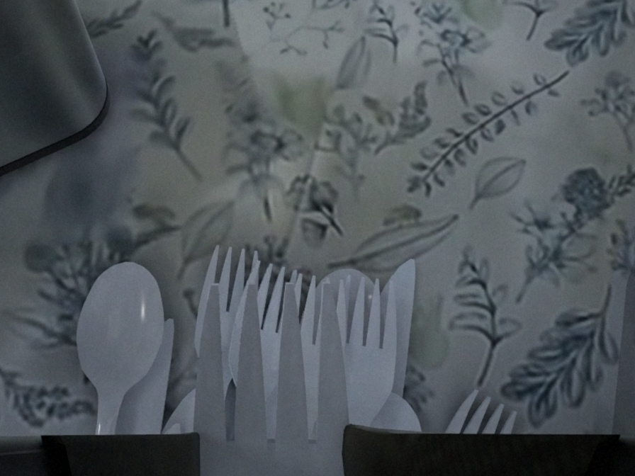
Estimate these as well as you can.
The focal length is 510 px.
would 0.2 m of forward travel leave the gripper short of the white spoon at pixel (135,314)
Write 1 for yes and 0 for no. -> 0
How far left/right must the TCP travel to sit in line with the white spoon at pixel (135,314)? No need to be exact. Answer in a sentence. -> The left/right displacement of the white spoon at pixel (135,314) relative to the tool tip is 0.05 m left.
